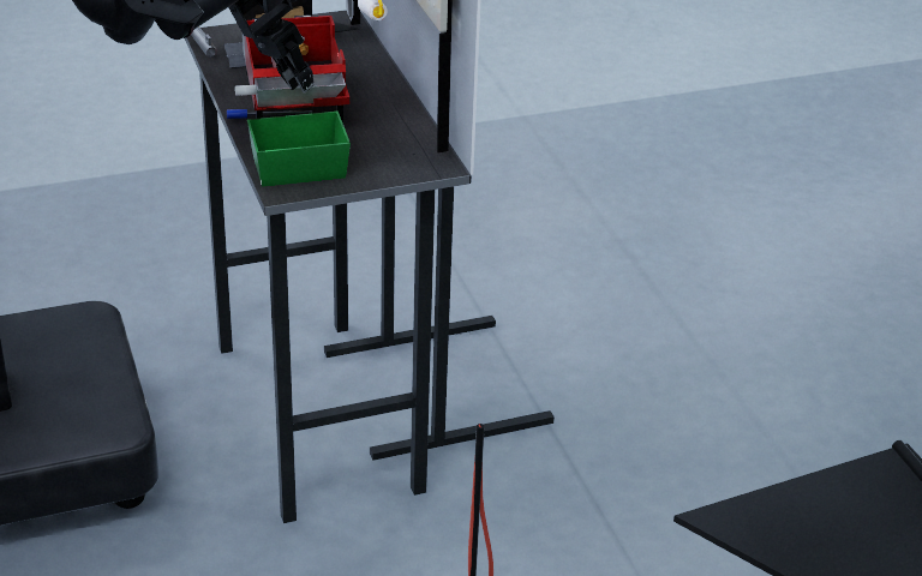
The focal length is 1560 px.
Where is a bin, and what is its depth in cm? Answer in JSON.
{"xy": [291, 148], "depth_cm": 289.1}
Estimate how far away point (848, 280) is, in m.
4.251
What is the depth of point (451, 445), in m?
3.640
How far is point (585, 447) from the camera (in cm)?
365.3
